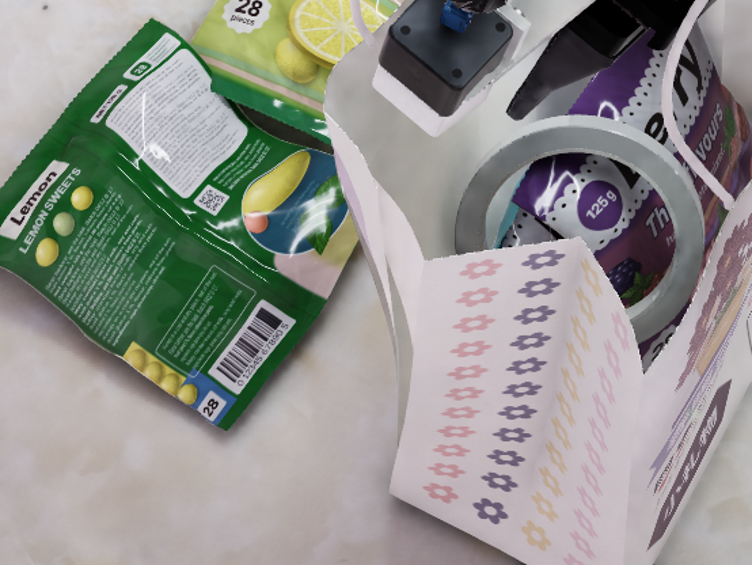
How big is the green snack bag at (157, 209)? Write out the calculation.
Actual size: about 15.0 cm
Endpoints: (51, 126), (309, 328)
Apparent size = sqrt((309 - 51)^2 + (328 - 126)^2) = 328 px
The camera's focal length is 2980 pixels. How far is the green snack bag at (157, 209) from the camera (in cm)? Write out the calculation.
Distance = focal length * actual size / apparent size = 2980 * 15.0 / 328 = 136.3 cm
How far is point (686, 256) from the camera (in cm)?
116.8
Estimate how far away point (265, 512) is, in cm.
130.2
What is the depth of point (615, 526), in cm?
117.8
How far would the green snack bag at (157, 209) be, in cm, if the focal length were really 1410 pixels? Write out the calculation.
Distance = focal length * actual size / apparent size = 1410 * 15.0 / 328 = 64.5 cm
